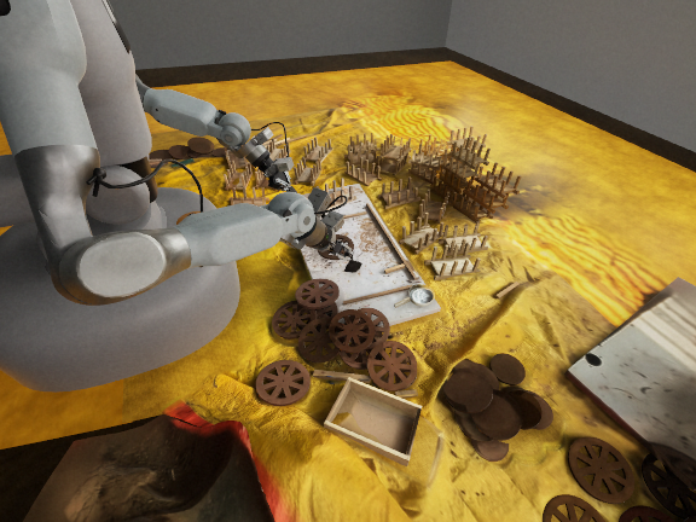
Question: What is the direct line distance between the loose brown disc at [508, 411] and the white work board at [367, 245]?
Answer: 27.0 inches

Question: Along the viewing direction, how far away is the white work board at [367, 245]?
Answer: 51.2 inches

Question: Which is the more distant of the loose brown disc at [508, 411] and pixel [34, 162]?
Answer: the loose brown disc at [508, 411]

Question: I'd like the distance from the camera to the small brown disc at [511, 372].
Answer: 37.2 inches

